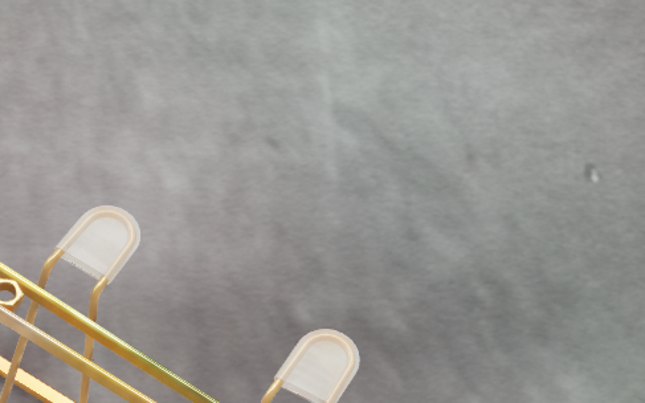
**How far are point (13, 206) and point (125, 350) from each other (centimeters)? Round it. Tell me briefly.**
Between point (13, 206) and point (125, 350), the distance is 24 centimetres.

**depth from camera for point (147, 77)
Answer in centimeters. Round it. Answer in a sentence.**
From the viewpoint of this photo, point (147, 77) is 189 centimetres away.

**What's the distance from my viewpoint to point (125, 350) (centimeters)? Round it. Answer in a sentence.**
Relative to the camera, point (125, 350) sits at a depth of 163 centimetres.

**What distance separates point (350, 277) from the camera (centimeters)? Round it. Tell me briefly.**
In camera coordinates, point (350, 277) has a depth of 186 centimetres.

**what depth is point (241, 149) at
Answer in centimeters. Round it. Tell me briefly.**
The scene depth at point (241, 149) is 188 centimetres.

**How far is point (350, 277) to point (366, 35) (centimeters)? Round it. Answer in a sentence.**
The real-world distance between point (350, 277) and point (366, 35) is approximately 10 centimetres.

**Point (138, 182) and point (147, 77): distance (centimeters)? Round it. Answer in a sentence.**
The segment joining point (138, 182) and point (147, 77) has a length of 4 centimetres.

